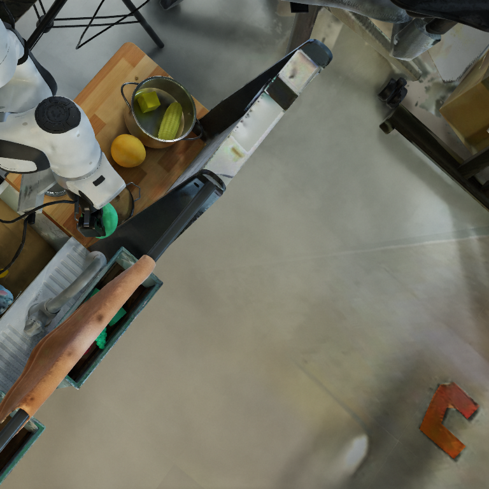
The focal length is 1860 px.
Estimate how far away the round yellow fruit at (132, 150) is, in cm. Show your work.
Physical span ≈ 6.5 cm
Endpoints: (110, 150), (145, 150)
Apparent span = 145 − 110 = 35 px
Distance = focal length × physical span / apparent span = 1860 × 6.5 / 35 = 345.4 cm
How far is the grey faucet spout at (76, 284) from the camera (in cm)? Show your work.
Physical span ≈ 14.7 cm
Endpoints: (52, 313), (102, 253)
Apparent span = √((102 − 52)² + (313 − 253)²) = 78 px
Distance = focal length × physical span / apparent span = 1860 × 14.7 / 78 = 350.5 cm
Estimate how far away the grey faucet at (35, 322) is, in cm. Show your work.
Physical span ≈ 5.0 cm
Endpoints: (25, 333), (45, 313)
Apparent span = √((45 − 25)² + (333 − 313)²) = 28 px
Distance = focal length × physical span / apparent span = 1860 × 5.0 / 28 = 332.1 cm
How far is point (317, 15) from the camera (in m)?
4.555
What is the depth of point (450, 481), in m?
4.359
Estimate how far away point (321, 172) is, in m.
4.435
